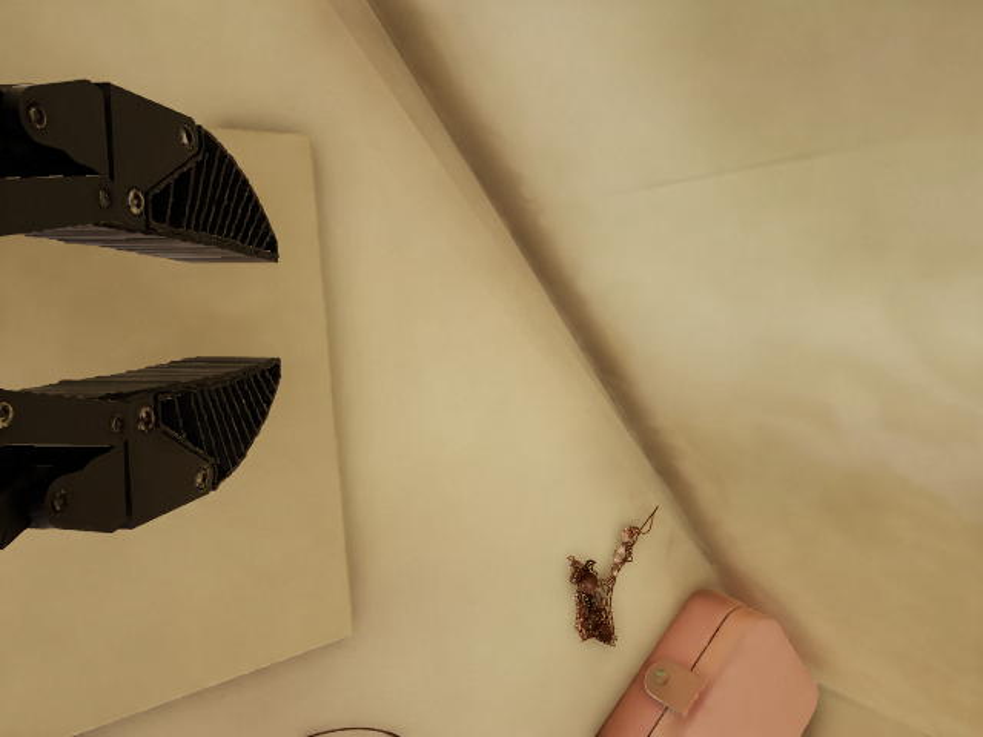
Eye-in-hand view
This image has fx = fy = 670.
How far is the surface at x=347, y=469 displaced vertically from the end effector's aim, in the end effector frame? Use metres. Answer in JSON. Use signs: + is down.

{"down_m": 0.074}

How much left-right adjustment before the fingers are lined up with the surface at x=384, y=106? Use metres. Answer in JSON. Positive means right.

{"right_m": 0.010}

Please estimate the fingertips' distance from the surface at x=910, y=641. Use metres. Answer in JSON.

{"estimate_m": 0.390}

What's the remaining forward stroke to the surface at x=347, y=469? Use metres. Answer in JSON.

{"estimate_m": 0.116}

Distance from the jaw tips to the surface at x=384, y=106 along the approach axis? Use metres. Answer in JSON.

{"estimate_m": 0.130}

